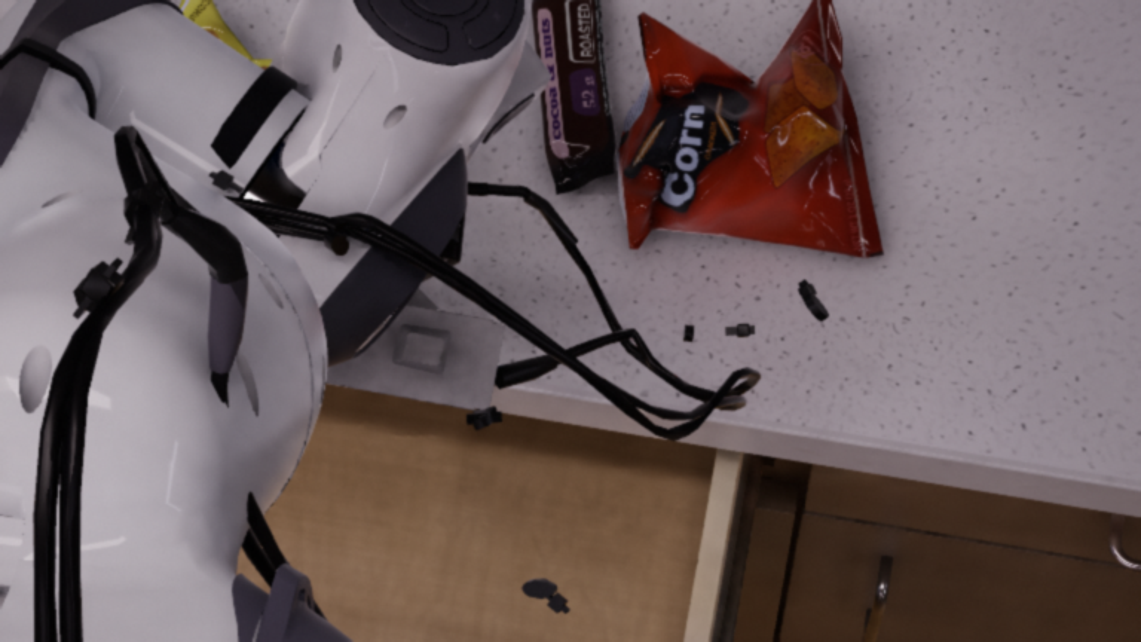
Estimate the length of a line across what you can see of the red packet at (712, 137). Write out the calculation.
True size ≈ 12.1 cm
Endpoints: (619, 144), (858, 127)
Size in the image = √((858 - 619)² + (144 - 127)²) = 240 px
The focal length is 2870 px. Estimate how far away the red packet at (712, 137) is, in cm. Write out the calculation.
Distance from the camera = focal length × true size / size in the image = 2870 × 12.1 / 240 = 144.7 cm
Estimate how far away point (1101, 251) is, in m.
1.444
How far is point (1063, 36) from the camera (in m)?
1.492
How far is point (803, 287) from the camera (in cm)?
125.2
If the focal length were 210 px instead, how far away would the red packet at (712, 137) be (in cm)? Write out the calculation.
Distance from the camera = focal length × true size / size in the image = 210 × 12.1 / 240 = 10.6 cm
